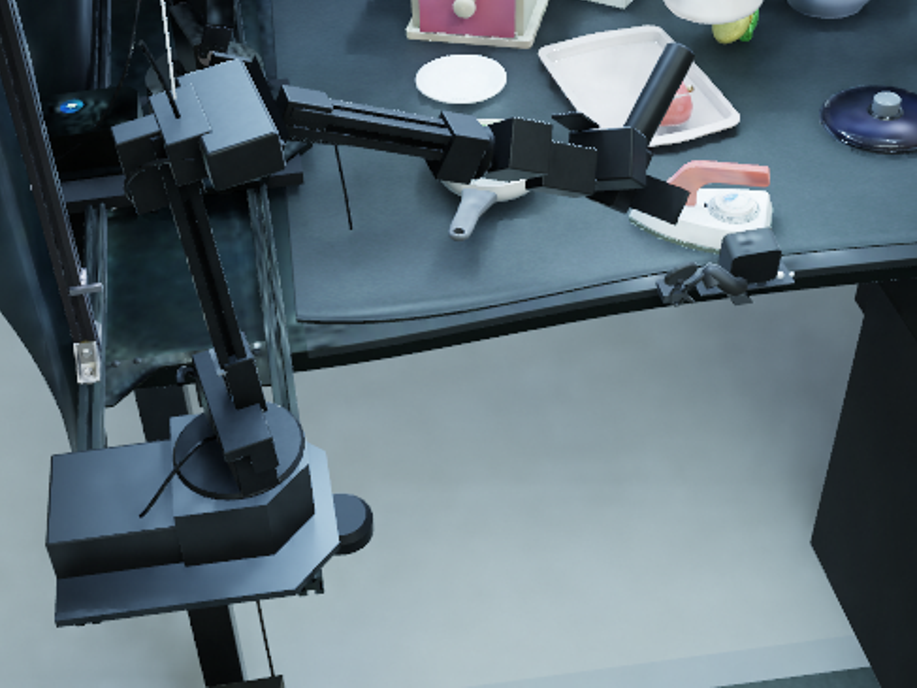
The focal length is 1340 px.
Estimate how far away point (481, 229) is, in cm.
131.5
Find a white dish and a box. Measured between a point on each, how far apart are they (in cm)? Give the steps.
White dish: at (449, 76), depth ≈ 152.4 cm
Box: at (458, 0), depth ≈ 152.6 cm
Difference in the image plane ≈ 8.6 cm
Depth difference = 152.6 − 152.4 = 0.2 cm
Straight-line distance = √(difference in the image plane² + depth difference²) = √(8.6² + 0.2²) = 8.6 cm
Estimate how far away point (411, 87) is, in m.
1.521
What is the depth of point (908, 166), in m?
1.320
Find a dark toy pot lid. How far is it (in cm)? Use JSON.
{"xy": [880, 131], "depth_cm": 134.7}
